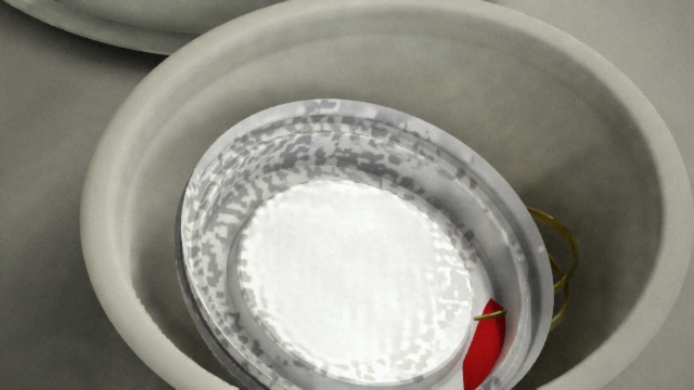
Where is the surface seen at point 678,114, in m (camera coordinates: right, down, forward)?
(0.098, -0.024, 0.623)

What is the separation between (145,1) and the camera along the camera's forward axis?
62.8 cm

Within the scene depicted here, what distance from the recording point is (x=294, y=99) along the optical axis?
586 millimetres

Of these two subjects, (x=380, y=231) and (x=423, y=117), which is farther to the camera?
(x=423, y=117)

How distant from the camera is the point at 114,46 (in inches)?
25.38

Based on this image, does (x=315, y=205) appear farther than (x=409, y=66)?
No

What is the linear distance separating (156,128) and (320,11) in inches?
2.25

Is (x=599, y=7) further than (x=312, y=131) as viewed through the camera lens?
Yes

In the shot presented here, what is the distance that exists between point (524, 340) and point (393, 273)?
38mm

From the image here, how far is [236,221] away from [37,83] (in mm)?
120

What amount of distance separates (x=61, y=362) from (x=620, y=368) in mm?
157

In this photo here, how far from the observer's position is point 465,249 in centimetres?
55.9

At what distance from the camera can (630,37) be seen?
0.645 metres

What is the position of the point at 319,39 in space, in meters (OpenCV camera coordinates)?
(-0.008, -0.043, 0.581)

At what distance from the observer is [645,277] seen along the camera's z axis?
20.30 inches

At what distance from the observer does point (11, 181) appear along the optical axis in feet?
1.995

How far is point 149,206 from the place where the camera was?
0.554 meters

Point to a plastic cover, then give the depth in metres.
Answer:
[348, 246], 0.540 metres
